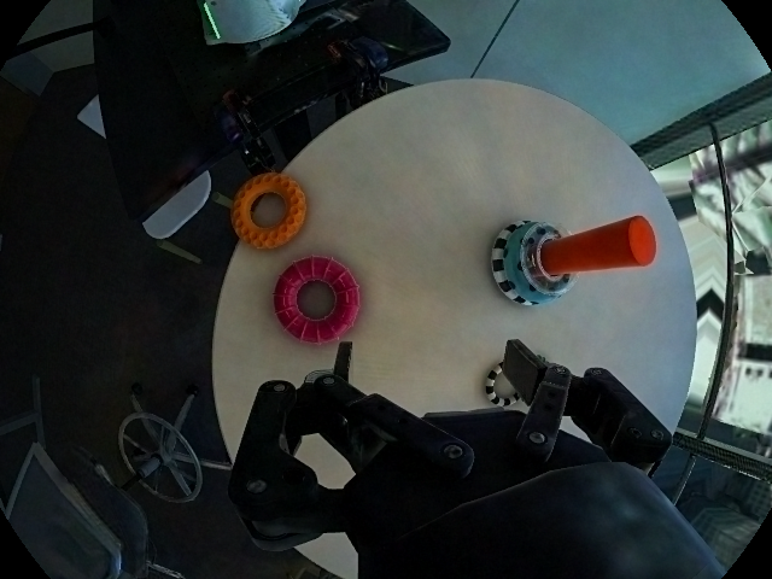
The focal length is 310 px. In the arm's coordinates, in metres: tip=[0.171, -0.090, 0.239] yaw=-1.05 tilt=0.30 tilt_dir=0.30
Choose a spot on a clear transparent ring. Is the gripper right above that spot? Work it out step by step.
Clear transparent ring: at (563, 286)
Spot straight below the gripper: (389, 321)
Gap right in the image ≈ 0.181 m
Gap up in the image ≈ 0.039 m
Image right, in the arm's axes = (cos(yaw), sin(yaw)) = (cos(-1.05), sin(-1.05)) = (0.498, -0.867)
Image up, in the arm's axes = (-sin(yaw), cos(yaw)) = (0.867, 0.498)
Move = gap right × image right + gap up × image up = 0.181 × (0.498, -0.867) + 0.039 × (0.867, 0.498) = (0.124, -0.138) m
Target = tip + move = (0.171, -0.090) + (0.124, -0.138) = (0.295, -0.228) m
Length of the move = √(0.124² + (-0.138)²) = 0.186 m
Lined up (within 0.02 m)? 0.186 ≥ 0.02, so no
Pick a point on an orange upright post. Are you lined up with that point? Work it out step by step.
Orange upright post: at (573, 255)
Spot straight below the gripper: (389, 321)
Gap right in the image ≈ 0.157 m
Gap up in the image ≈ 0.066 m
Image right, in the arm's axes = (cos(yaw), sin(yaw)) = (cos(-1.05), sin(-1.05)) = (0.498, -0.867)
Image up, in the arm's axes = (-sin(yaw), cos(yaw)) = (0.867, 0.498)
Move = gap right × image right + gap up × image up = 0.157 × (0.498, -0.867) + 0.066 × (0.867, 0.498) = (0.135, -0.103) m
Target = tip + move = (0.171, -0.090) + (0.135, -0.103) = (0.306, -0.193) m
Length of the move = √(0.135² + (-0.103)²) = 0.170 m
Lined up (within 0.02 m)? 0.170 ≥ 0.02, so no
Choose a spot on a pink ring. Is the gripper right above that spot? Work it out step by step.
Pink ring: at (297, 276)
Spot straight below the gripper: (389, 321)
Gap right in the image ≈ -0.100 m
Gap up in the image ≈ 0.049 m
Image right, in the arm's axes = (cos(yaw), sin(yaw)) = (cos(-1.05), sin(-1.05)) = (0.498, -0.867)
Image up, in the arm's axes = (-sin(yaw), cos(yaw)) = (0.867, 0.498)
Move = gap right × image right + gap up × image up = -0.100 × (0.498, -0.867) + 0.049 × (0.867, 0.498) = (-0.007, 0.111) m
Target = tip + move = (0.171, -0.090) + (-0.007, 0.111) = (0.164, 0.021) m
Length of the move = √((-0.007)² + 0.111²) = 0.111 m
Lined up (within 0.02 m)? 0.111 ≥ 0.02, so no
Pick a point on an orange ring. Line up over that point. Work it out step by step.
Orange ring: at (282, 228)
Spot straight below the gripper: (389, 321)
Gap right in the image ≈ -0.118 m
Gap up in the image ≈ 0.101 m
Image right, in the arm's axes = (cos(yaw), sin(yaw)) = (cos(-1.05), sin(-1.05)) = (0.498, -0.867)
Image up, in the arm's axes = (-sin(yaw), cos(yaw)) = (0.867, 0.498)
Move = gap right × image right + gap up × image up = -0.118 × (0.498, -0.867) + 0.101 × (0.867, 0.498) = (0.029, 0.153) m
Target = tip + move = (0.171, -0.090) + (0.029, 0.153) = (0.200, 0.063) m
Length of the move = √(0.029² + 0.153²) = 0.156 m
Lined up to begin with (within 0.02 m)? 0.156 ≥ 0.02, so no
